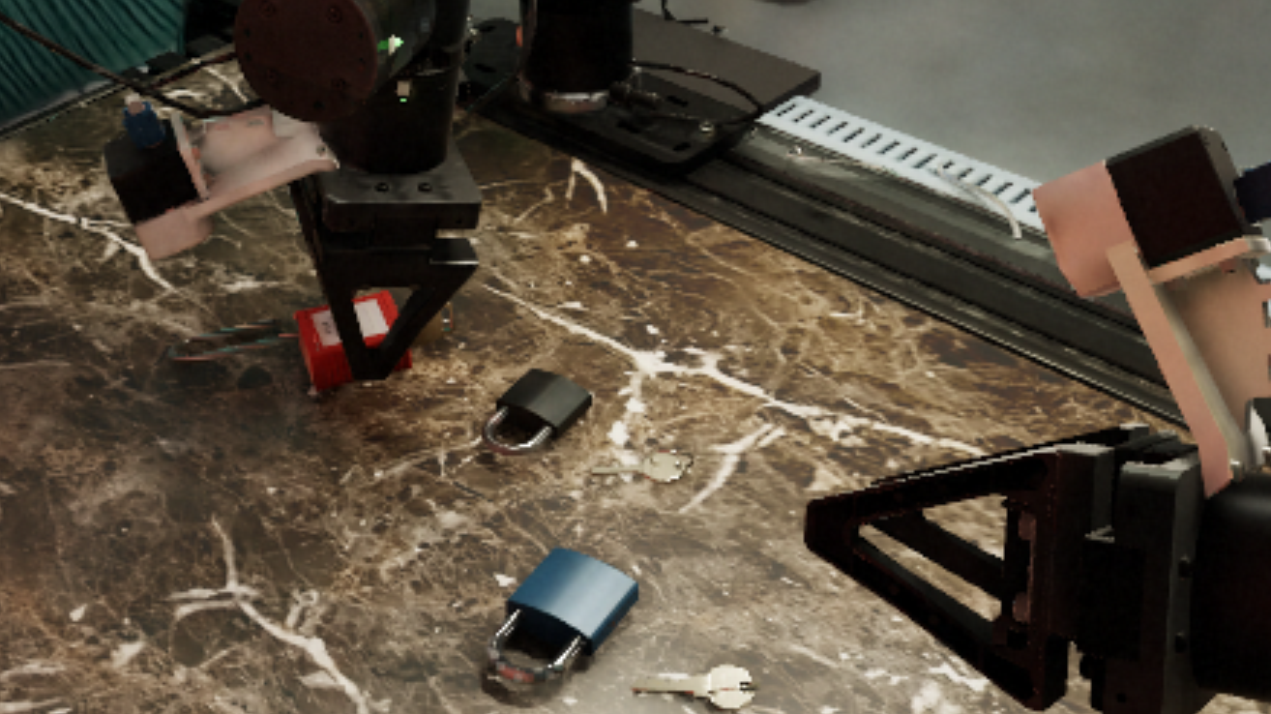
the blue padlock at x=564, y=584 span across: 1.5 inches.
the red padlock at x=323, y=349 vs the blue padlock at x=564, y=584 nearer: The blue padlock.
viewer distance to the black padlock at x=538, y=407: 29.4 inches.
